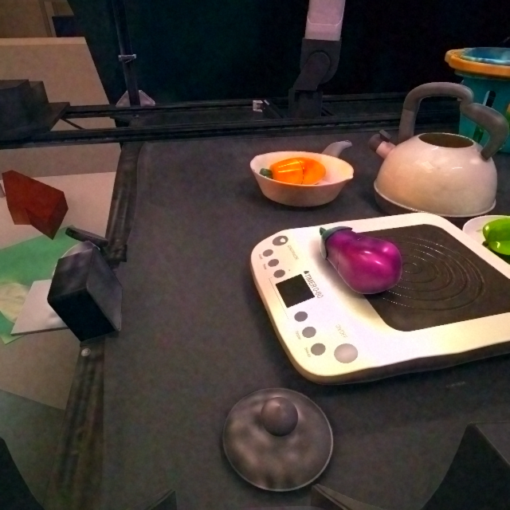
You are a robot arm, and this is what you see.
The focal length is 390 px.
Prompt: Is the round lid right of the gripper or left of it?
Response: right

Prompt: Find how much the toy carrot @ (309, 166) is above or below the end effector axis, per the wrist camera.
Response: 81 millimeters up

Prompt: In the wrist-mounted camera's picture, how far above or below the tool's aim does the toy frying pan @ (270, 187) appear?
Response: 63 millimeters up

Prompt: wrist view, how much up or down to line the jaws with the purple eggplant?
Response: 49 millimeters up

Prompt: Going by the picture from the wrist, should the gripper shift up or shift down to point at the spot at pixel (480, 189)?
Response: up

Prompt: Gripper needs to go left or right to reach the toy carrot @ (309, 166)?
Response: right

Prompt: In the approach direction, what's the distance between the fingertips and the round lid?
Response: 43 millimeters

